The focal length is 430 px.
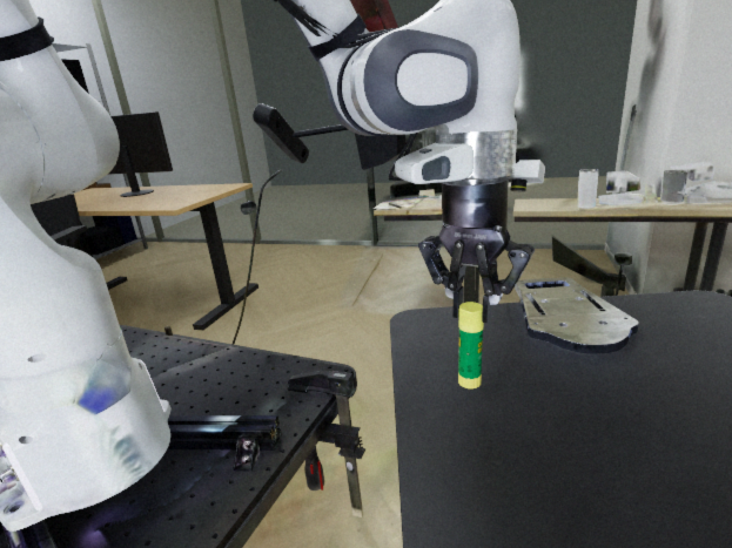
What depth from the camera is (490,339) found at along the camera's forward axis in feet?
2.578

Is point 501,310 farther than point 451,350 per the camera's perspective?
Yes

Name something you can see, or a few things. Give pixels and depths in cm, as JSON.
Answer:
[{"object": "silver metal plate", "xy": [593, 326], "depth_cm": 76.2}]

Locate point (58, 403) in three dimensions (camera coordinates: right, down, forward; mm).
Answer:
(-280, 118, 394)

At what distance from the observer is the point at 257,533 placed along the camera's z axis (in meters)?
1.279

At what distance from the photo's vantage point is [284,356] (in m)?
0.767

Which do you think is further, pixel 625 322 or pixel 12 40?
pixel 625 322

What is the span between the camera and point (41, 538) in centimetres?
41.3

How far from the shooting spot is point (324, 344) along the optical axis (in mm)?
2258

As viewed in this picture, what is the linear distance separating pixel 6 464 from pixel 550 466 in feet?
1.924

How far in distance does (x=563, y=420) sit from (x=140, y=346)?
73.6 cm

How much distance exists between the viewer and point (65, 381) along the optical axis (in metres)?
0.392

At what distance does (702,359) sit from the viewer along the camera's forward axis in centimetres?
67.7

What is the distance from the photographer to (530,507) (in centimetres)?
46.5

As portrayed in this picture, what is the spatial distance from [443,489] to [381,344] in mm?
1717

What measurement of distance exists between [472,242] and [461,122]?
0.459 ft

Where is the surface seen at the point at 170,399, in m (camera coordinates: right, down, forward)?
(-0.295, 0.190, 0.654)

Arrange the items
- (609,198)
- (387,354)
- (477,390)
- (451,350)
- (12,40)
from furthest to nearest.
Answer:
(387,354)
(609,198)
(451,350)
(477,390)
(12,40)
